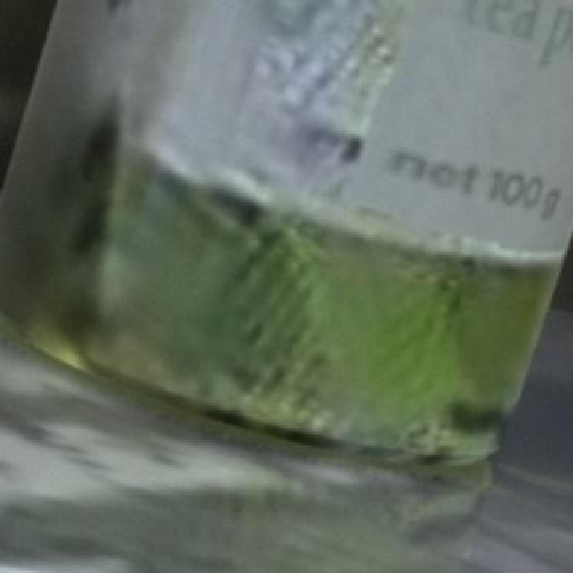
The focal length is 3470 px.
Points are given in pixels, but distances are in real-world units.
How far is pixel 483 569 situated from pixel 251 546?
3.5 cm

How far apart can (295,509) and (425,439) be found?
41mm

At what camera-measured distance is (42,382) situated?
16.87 inches

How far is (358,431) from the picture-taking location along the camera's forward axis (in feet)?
1.426

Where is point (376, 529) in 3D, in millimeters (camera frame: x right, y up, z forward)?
(11, -28, 407)

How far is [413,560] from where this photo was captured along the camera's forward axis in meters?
0.397

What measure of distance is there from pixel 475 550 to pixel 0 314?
0.247 feet

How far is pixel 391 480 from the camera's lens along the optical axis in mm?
434

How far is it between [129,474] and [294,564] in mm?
27

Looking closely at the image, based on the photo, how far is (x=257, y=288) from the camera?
0.428m

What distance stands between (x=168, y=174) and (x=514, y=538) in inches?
2.44

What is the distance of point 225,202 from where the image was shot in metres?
0.427

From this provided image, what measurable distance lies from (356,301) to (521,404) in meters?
0.087

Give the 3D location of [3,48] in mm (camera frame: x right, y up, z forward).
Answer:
(-45, 38, 548)

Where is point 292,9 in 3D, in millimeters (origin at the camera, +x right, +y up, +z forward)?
(1, 34, 423)

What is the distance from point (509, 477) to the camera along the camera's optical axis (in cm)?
45.8

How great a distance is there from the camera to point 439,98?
0.426 metres

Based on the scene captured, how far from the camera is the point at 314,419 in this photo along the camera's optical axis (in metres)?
0.432
